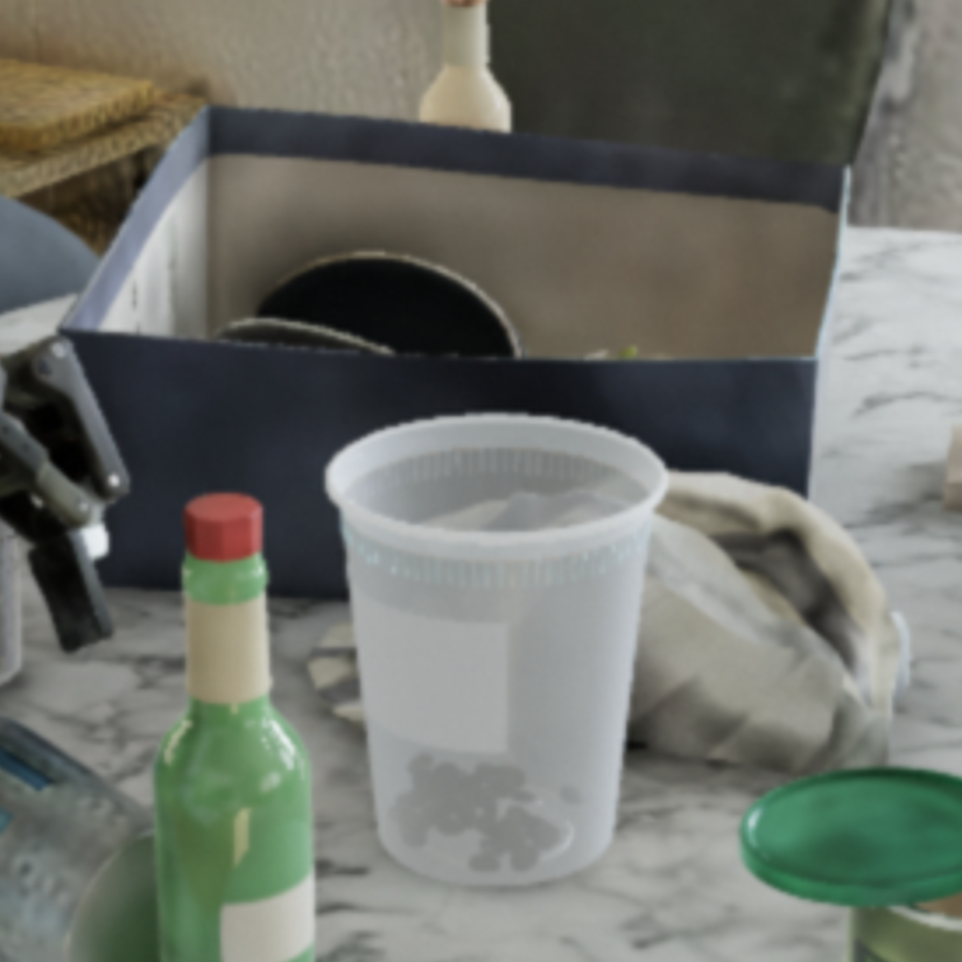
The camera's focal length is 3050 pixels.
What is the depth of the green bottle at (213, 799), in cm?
93.8
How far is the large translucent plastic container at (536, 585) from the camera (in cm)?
109.5
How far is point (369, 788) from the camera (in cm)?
112.9
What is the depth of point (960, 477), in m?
1.372
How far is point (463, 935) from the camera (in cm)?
103.4
